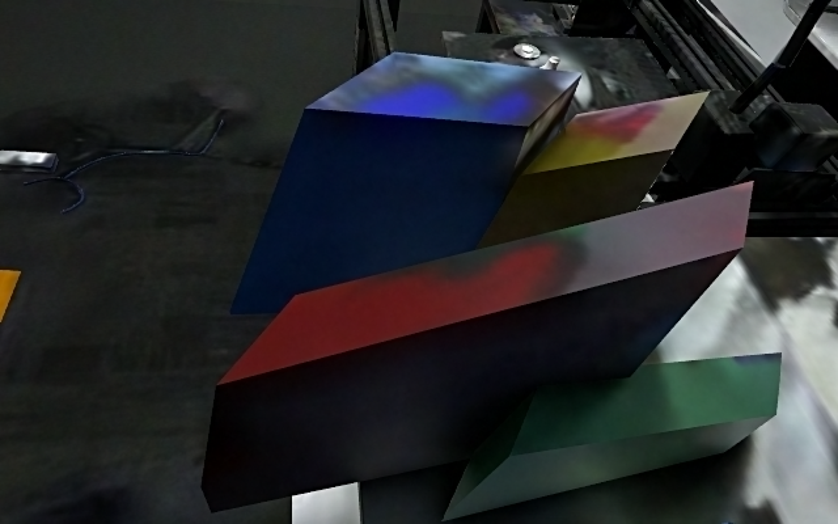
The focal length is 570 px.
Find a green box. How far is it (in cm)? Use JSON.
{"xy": [530, 460], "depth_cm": 22.6}
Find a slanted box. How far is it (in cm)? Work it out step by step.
Pixel: (599, 295)
Edges: (210, 419), (699, 297)
Size in pixels = √((699 - 210)² + (419 - 297)²) = 504 px
Physical size ≈ 17.6 cm
Distance from the camera = focal length × physical size / size in pixels = 570 × 17.6 / 504 = 19.9 cm
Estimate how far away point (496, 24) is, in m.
1.167
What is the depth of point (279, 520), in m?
1.469
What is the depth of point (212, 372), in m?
1.703
